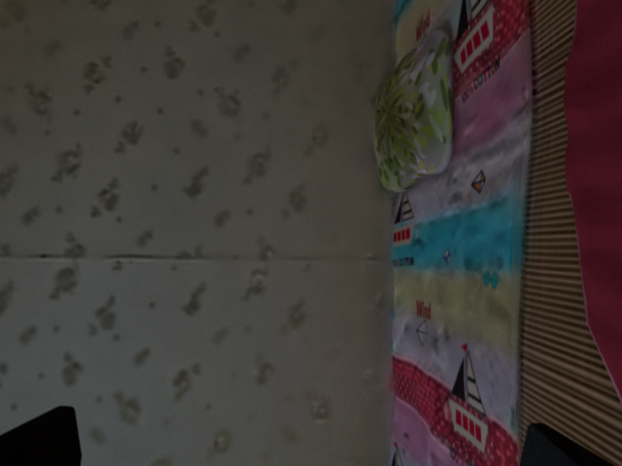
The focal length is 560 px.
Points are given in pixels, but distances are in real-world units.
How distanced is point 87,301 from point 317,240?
58.0 centimetres

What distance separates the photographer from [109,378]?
1.36m

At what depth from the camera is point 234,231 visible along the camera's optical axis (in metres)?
1.38

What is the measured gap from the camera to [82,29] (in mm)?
1386

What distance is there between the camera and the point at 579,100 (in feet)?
1.71

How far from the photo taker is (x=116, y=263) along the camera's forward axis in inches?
53.88

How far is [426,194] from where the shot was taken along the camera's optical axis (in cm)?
114.5

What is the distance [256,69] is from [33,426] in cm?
138.1

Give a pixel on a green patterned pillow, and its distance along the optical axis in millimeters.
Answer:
[416,150], 1103 millimeters

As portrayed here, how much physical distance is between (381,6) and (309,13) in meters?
0.18

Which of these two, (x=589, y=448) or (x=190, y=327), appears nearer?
(x=589, y=448)

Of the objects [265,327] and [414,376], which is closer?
[414,376]

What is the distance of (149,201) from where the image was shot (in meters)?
1.38

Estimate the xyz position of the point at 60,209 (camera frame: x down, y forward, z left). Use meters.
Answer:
(-0.058, 1.367, 0.612)

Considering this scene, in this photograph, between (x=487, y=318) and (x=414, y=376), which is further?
(x=414, y=376)

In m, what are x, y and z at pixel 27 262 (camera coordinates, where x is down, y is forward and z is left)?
(0.072, 1.359, 0.689)

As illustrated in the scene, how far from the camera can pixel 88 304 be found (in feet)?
4.47

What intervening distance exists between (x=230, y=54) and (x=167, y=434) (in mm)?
949
